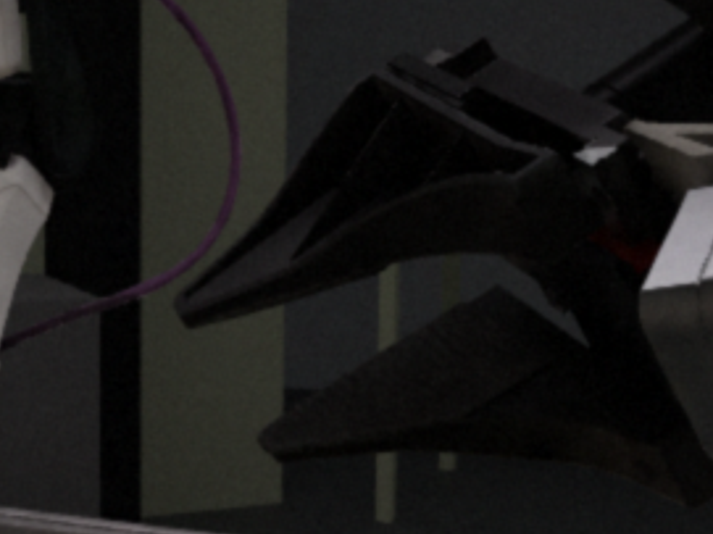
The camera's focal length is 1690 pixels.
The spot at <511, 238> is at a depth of 35.6 cm.
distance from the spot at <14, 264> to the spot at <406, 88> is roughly 60.2 cm
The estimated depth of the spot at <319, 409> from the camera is 44.4 cm.
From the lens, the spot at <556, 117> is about 37.8 cm away.
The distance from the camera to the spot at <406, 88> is 41.0 cm.
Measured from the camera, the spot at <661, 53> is 39.9 cm away.
